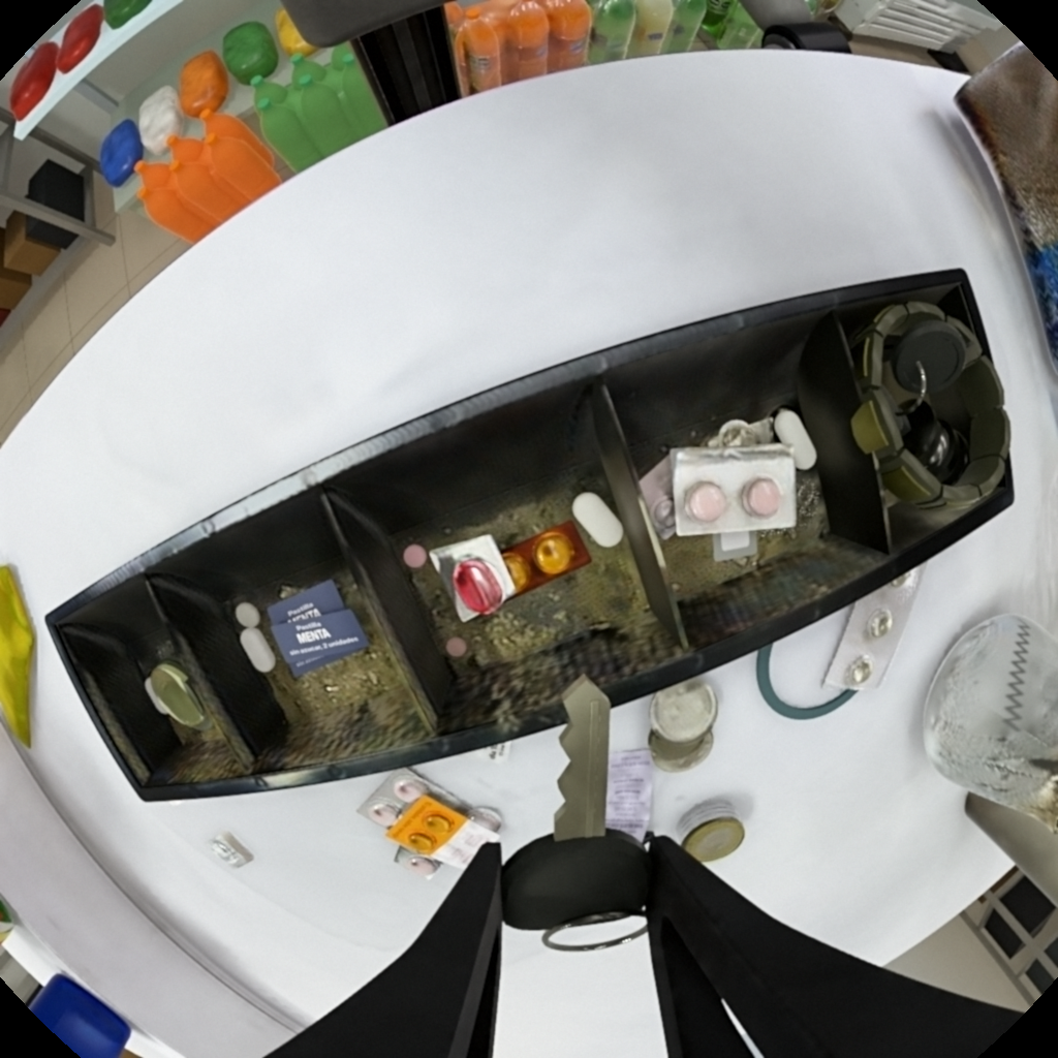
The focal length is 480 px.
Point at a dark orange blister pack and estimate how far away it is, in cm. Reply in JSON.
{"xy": [569, 549], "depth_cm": 13.6}
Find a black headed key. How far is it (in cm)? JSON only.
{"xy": [564, 876], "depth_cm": 6.4}
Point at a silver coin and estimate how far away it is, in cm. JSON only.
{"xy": [692, 722], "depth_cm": 14.3}
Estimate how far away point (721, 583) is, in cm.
13.9
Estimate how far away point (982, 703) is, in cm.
11.6
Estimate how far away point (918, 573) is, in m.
0.139
